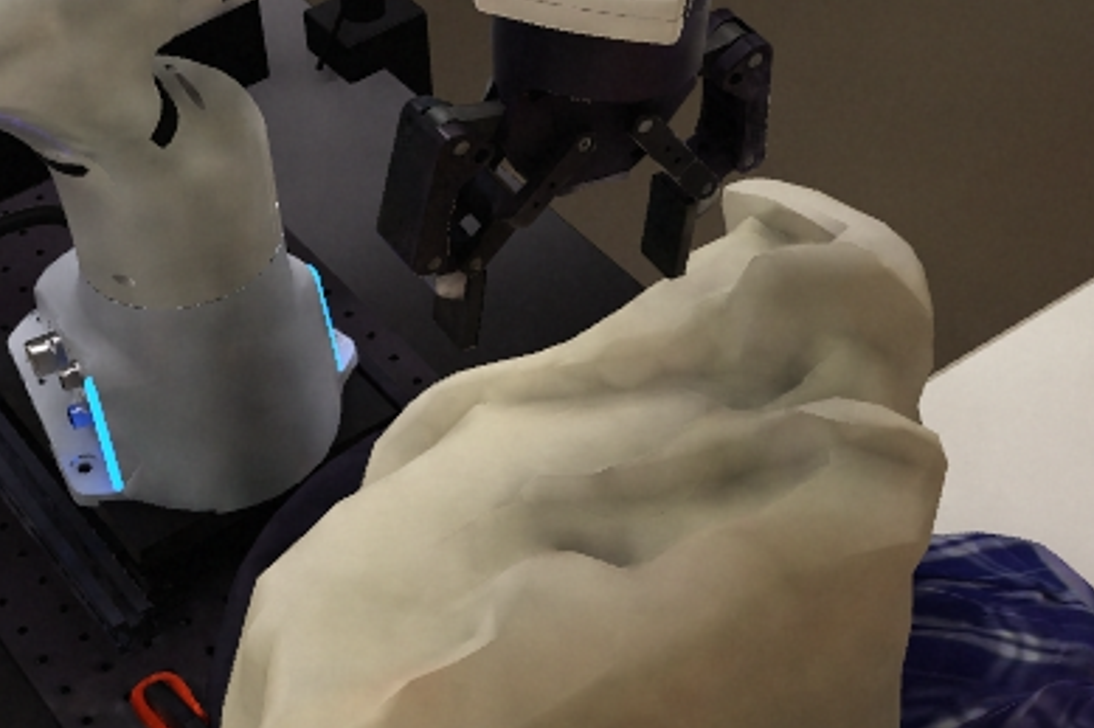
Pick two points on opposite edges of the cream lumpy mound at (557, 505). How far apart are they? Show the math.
Actual size ~ 23.1 cm
Opposite edges: (332, 505), (939, 505)
Size in pixels = 939 - 332 = 607 px
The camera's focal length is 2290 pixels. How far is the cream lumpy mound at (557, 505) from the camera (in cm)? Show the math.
Depth = focal length * actual size / size in pixels = 2290 * 23.1 / 607 = 87.1 cm
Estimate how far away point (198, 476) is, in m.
1.250
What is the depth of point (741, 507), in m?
0.850
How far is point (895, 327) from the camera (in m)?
0.922
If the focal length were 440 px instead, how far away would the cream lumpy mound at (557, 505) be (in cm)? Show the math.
Depth = focal length * actual size / size in pixels = 440 * 23.1 / 607 = 16.7 cm
